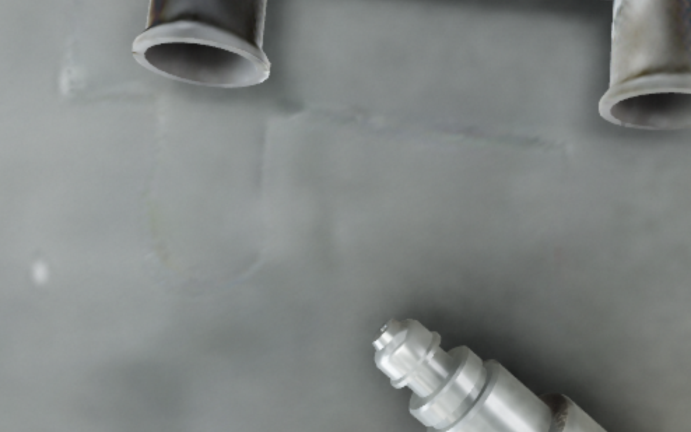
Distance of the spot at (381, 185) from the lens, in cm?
14.0cm
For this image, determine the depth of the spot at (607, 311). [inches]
5.6in
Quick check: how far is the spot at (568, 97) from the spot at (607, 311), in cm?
3.7cm
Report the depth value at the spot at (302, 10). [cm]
13.6cm
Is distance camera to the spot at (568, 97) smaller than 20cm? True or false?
true
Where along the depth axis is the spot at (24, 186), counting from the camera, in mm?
141mm
